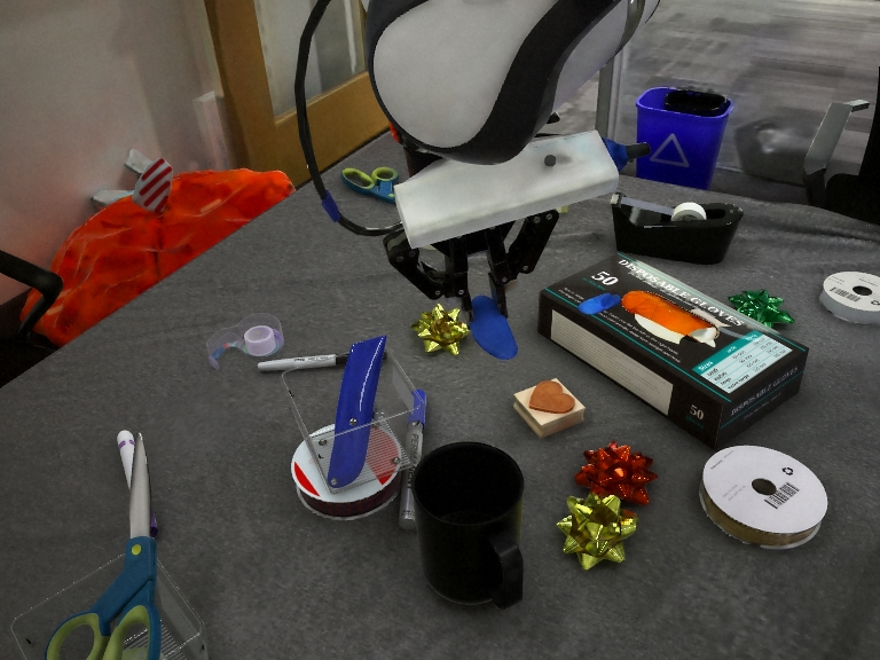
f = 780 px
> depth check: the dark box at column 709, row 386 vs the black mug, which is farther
the dark box
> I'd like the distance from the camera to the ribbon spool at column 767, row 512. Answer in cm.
64.1 cm
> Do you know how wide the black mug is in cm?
7.7 cm
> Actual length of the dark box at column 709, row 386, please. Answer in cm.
25.9 cm
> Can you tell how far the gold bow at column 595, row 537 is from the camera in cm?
62.9 cm
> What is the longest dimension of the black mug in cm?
12.3 cm
